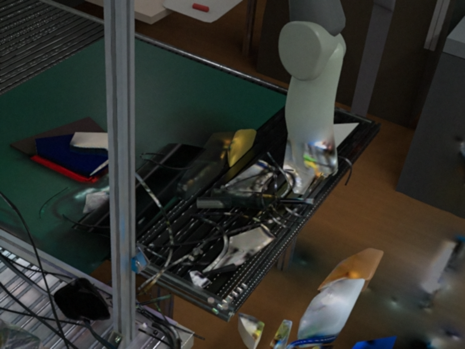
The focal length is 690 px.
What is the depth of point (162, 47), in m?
2.38
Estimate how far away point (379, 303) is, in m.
2.47
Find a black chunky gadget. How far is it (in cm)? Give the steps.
Pixel: (83, 305)
Opposite edges: (67, 283), (93, 320)
Span in the image = sqrt((93 - 67)**2 + (320 - 283)**2) = 45 px
Physical span ~ 9.1 cm
Depth = focal length * physical span / span in the image = 690 * 9.1 / 45 = 139.5 cm
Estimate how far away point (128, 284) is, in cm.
121.3
